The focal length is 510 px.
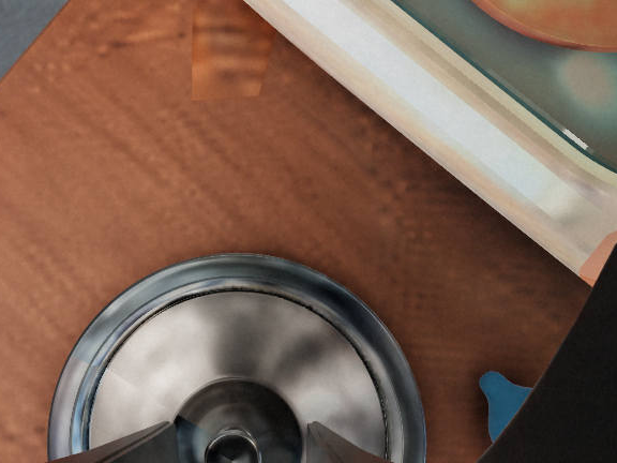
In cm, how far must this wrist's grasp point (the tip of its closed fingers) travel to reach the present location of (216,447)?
0.7

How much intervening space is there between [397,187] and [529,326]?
0.169 feet

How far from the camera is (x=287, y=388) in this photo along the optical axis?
0.431ft

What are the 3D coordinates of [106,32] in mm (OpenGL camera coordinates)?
(-55, 54, -135)

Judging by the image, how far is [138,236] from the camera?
0.14m

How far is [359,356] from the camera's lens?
5.39 inches

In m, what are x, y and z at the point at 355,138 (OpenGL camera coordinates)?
(0.012, 0.025, -0.139)

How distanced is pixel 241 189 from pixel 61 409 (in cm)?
7.5

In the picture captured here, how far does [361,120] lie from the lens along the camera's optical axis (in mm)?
139

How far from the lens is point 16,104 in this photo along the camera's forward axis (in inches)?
5.26

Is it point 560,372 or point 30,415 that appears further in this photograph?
point 30,415

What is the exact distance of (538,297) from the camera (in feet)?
0.46

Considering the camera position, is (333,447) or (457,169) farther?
(457,169)

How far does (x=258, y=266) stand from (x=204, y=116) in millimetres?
43

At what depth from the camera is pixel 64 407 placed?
0.423ft

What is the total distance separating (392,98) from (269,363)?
2.85 inches

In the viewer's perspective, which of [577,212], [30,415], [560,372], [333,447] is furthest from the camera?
[30,415]

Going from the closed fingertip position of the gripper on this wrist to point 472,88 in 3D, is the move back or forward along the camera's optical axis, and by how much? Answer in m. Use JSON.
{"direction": "back", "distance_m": 0.024}

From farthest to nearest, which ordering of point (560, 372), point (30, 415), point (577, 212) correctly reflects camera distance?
point (30, 415), point (577, 212), point (560, 372)

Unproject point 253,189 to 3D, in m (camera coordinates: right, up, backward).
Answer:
(-0.015, 0.011, -0.137)

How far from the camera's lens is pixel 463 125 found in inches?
4.15

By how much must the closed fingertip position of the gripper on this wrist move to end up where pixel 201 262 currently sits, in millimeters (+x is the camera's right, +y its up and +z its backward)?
(-12, 41, -11)

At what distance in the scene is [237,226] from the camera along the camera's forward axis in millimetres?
137

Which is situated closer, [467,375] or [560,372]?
[560,372]

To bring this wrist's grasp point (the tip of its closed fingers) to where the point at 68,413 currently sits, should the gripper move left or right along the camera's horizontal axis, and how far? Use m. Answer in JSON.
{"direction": "left", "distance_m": 0.047}

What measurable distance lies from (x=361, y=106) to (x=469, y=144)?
1.57 inches

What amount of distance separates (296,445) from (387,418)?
1.00 inches
